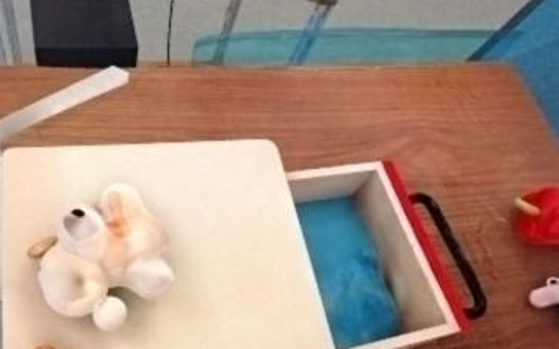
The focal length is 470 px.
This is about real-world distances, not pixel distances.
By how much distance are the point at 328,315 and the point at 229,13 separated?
93.8 centimetres

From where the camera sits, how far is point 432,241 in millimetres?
422

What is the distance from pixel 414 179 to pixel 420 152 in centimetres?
3.4

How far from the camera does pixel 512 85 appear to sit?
1.885 ft

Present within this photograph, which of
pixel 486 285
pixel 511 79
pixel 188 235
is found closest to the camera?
pixel 188 235

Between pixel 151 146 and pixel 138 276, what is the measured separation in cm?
8.7

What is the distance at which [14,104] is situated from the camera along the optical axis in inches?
13.86

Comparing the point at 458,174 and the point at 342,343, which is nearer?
the point at 342,343

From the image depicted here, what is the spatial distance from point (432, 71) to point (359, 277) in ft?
1.00

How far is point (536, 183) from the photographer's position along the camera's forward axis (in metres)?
0.50

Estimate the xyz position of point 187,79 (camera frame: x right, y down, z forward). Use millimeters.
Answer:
(-85, -85, 424)

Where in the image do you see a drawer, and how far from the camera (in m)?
(401, 248), 0.309 m

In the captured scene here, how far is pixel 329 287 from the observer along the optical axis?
31.2 centimetres

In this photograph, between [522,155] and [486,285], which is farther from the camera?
[522,155]

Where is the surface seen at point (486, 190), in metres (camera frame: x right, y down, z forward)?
(0.187, 0.017, 0.475)

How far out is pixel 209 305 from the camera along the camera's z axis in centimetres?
21.9

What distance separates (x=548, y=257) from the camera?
457 millimetres

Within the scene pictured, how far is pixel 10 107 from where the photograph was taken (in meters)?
0.35
